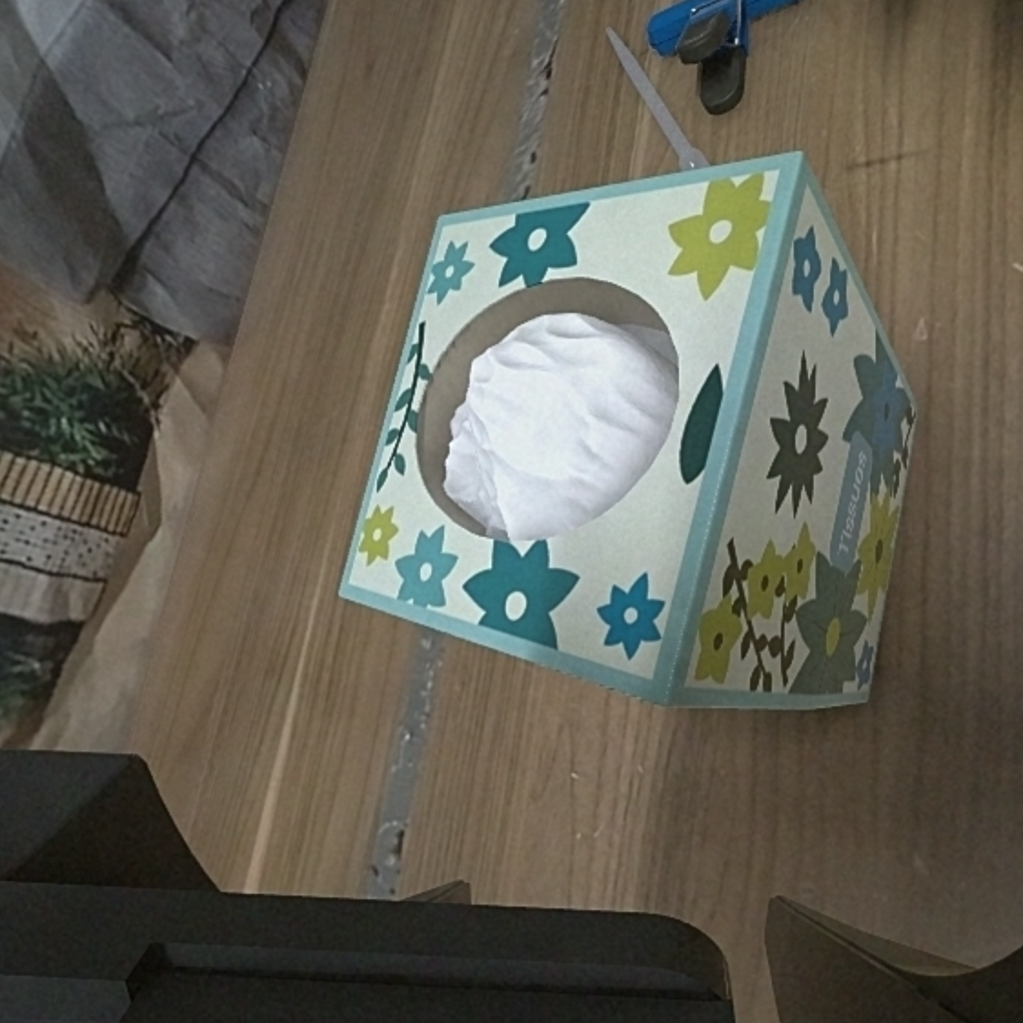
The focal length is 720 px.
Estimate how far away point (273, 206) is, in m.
0.548
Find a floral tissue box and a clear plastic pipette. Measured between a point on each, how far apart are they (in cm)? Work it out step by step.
Floral tissue box: at (690, 590), depth: about 13.3 cm
Clear plastic pipette: at (628, 60), depth: about 36.0 cm
Offset across the image: about 23.6 cm
Depth offset = 36.0 - 13.3 = 22.7 cm
Total distance = sqrt(offset across the image^2 + depth offset^2) = sqrt(23.6^2 + 22.7^2) = 32.7 cm
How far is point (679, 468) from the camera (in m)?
0.141
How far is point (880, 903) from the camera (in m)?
0.220
